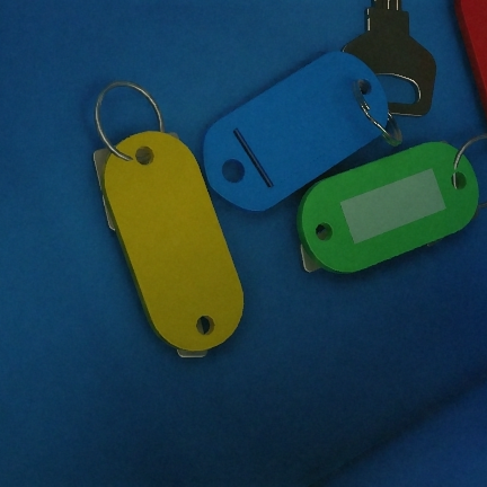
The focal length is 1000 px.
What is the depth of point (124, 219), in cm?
20.7
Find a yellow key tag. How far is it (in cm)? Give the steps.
Pixel: (192, 279)
Opposite edges: (116, 234), (210, 200)
Apparent size = sqrt((210 - 116)^2 + (234 - 200)^2) = 100 px
Real size ≈ 2.2 cm
Distance = focal length * real size / apparent size = 1000 * 2.2 / 100 = 22.0 cm
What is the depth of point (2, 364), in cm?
20.2
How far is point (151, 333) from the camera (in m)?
0.212
